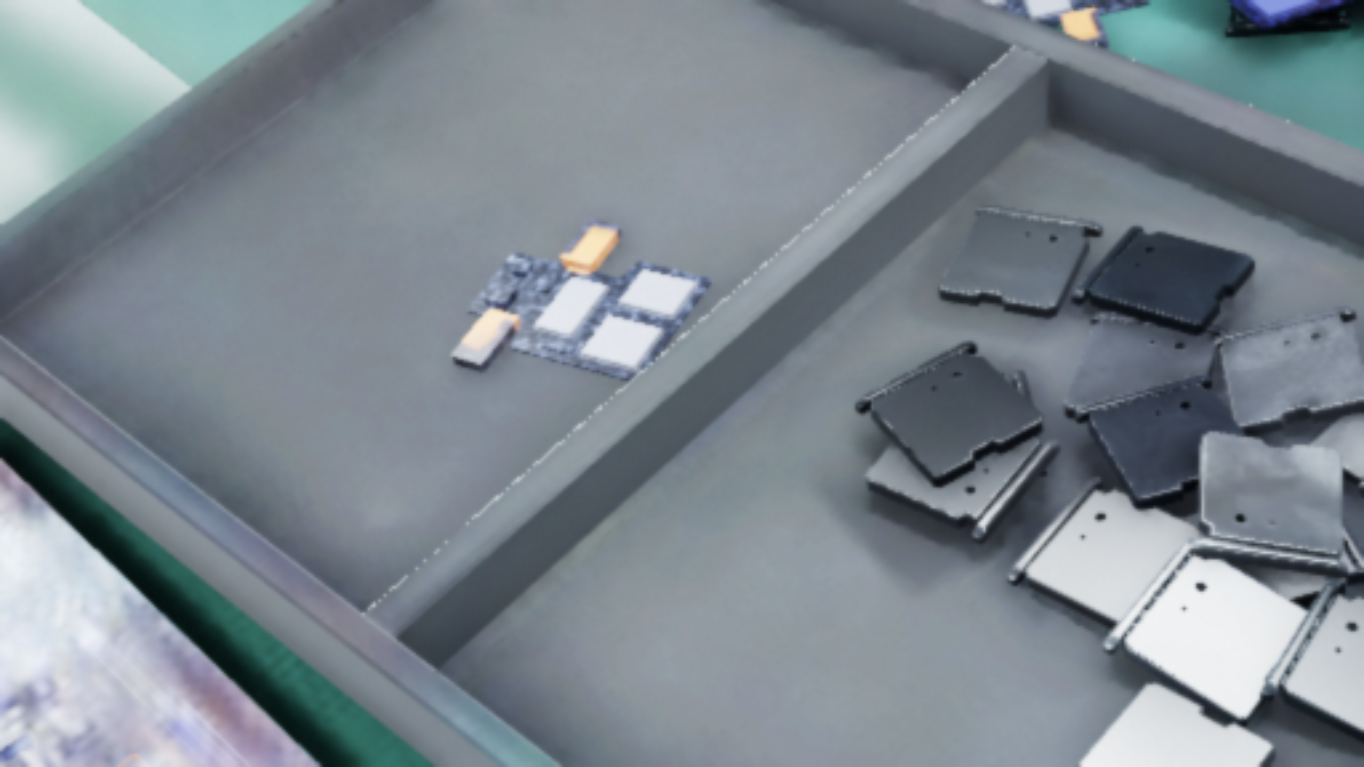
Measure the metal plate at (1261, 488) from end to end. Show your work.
Real size ≈ 3.8 cm
Opposite edges: (1199, 493), (1342, 515)
Apparent size = √((1342 − 1199)² + (515 − 493)²) = 145 px
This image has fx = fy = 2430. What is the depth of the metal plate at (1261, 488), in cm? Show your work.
Depth = focal length × real size / apparent size = 2430 × 3.8 / 145 = 63.7 cm
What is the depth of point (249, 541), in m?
0.685
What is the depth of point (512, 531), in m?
0.672
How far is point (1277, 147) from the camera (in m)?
0.725
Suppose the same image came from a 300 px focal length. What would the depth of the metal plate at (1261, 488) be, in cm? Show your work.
Depth = focal length × real size / apparent size = 300 × 3.8 / 145 = 7.9 cm
